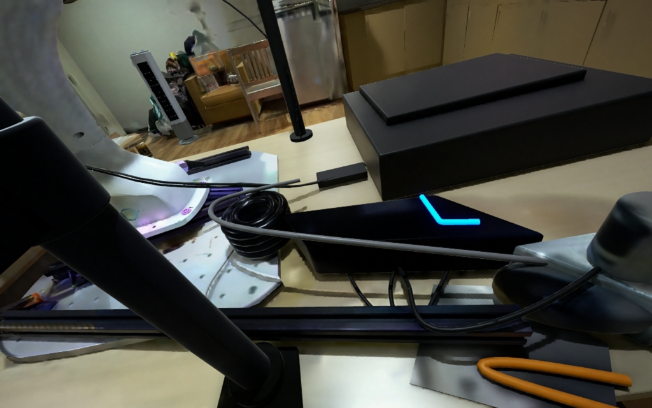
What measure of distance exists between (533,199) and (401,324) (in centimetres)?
29.3

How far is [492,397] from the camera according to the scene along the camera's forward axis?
0.205m

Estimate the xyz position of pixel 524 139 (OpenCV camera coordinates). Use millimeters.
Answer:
(300, -97, 380)

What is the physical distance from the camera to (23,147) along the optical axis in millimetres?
97

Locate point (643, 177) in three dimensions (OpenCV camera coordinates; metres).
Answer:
(0.447, -0.037, 0.355)

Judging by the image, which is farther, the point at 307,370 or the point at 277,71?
the point at 277,71

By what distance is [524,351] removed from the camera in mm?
225

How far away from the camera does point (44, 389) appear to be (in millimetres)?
289

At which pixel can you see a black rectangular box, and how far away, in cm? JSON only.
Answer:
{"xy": [586, 104], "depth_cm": 36.4}

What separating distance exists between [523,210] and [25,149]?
468 millimetres

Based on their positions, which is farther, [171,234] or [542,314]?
[171,234]

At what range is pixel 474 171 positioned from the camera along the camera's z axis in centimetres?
40.6

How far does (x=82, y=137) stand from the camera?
1.193 ft

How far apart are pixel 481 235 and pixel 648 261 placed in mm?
108

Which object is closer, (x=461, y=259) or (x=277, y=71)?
(x=461, y=259)

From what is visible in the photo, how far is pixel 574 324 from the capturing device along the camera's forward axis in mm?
215

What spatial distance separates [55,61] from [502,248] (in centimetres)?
59.5

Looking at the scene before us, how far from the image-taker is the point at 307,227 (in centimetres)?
32.5
